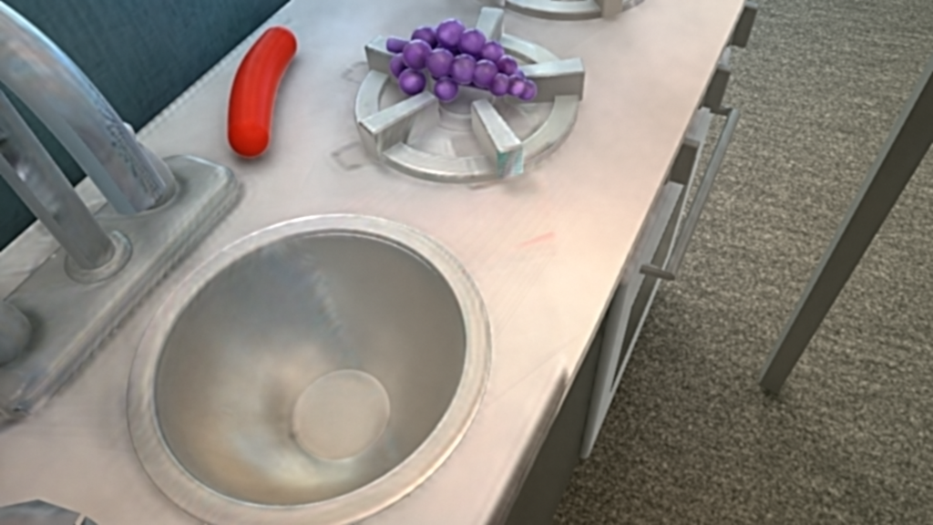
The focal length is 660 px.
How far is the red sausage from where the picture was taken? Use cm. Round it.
around 36 cm
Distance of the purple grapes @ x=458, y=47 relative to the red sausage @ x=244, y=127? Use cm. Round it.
around 12 cm
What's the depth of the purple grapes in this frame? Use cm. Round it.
around 36 cm
